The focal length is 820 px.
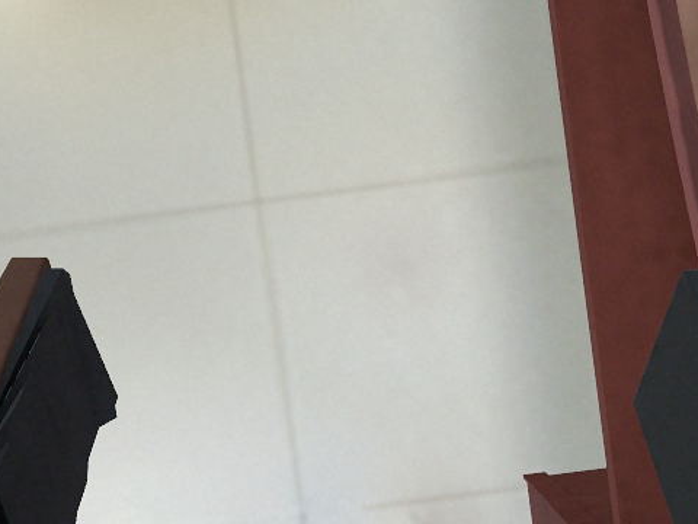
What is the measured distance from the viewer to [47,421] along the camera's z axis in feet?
0.291

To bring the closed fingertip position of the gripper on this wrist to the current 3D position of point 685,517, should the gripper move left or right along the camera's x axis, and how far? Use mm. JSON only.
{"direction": "right", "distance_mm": 36}

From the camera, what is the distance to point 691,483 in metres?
0.094

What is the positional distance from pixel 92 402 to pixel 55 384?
0.050 ft

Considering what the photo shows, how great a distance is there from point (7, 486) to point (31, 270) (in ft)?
0.087

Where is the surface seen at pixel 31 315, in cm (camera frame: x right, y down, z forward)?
(-3.5, 0.6, 9.0)

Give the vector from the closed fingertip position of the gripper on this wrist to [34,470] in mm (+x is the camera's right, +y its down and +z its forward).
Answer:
(-36, 12, -20)

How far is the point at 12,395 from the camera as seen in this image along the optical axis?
0.268 feet

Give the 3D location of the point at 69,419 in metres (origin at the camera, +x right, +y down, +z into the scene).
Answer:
(-0.033, 0.019, 0.097)

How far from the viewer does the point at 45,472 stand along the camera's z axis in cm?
8.8

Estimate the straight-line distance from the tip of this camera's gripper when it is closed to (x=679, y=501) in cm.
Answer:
4.1

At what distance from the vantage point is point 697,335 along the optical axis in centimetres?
9.3

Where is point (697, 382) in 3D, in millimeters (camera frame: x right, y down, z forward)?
(39, 14, 93)

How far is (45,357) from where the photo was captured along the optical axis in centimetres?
8.9

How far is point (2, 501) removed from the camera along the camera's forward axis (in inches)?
2.99

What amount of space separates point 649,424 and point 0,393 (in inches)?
3.10

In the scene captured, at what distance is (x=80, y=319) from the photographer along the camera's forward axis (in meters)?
0.100

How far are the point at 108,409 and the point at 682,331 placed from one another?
7.4 cm

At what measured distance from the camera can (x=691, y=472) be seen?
0.094 meters
